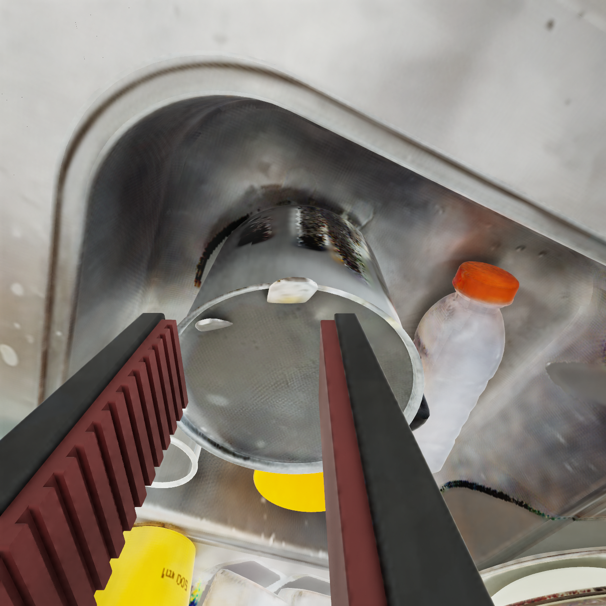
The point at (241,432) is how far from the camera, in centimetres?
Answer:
23.1
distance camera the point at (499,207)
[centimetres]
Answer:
16.0
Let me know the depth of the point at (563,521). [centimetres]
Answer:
29.5
